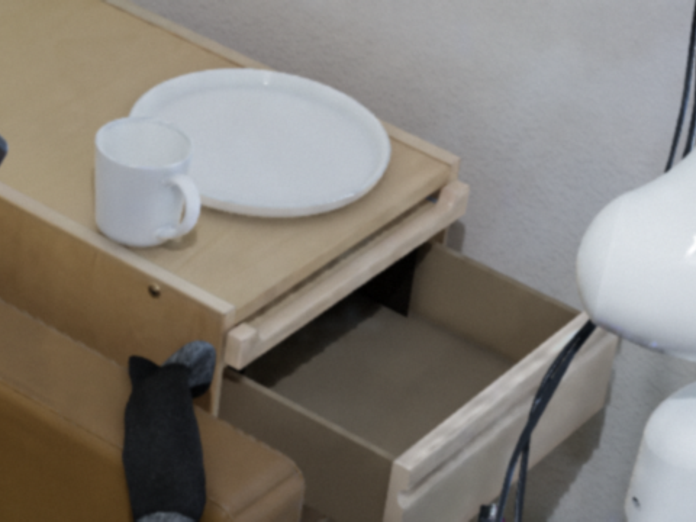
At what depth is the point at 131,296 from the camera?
2470 mm

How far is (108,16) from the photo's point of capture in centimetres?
284.7

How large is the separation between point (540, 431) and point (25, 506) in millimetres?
522

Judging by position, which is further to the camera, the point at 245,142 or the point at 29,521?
the point at 245,142

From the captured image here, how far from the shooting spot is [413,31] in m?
2.79

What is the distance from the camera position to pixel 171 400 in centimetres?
228.7

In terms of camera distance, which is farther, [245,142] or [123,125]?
[245,142]

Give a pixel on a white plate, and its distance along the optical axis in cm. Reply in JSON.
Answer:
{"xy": [341, 144], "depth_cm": 267.0}

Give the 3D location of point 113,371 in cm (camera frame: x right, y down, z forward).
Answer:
(-21.1, 10.0, 237.1)

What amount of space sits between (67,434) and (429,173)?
53.8 centimetres

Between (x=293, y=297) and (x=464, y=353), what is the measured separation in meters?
0.27

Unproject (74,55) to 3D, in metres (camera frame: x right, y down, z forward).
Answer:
(-0.287, -0.216, 2.768)

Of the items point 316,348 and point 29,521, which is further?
point 316,348

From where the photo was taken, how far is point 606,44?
2649mm

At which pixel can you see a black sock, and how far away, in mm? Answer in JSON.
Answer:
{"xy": [160, 453], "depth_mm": 2260}

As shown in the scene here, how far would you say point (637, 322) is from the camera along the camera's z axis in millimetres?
1769

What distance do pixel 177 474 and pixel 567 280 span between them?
690 mm

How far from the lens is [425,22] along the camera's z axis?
109.23 inches

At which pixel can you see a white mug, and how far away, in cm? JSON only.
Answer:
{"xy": [132, 218], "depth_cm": 244.8}

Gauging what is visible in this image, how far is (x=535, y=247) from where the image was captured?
280.6 cm
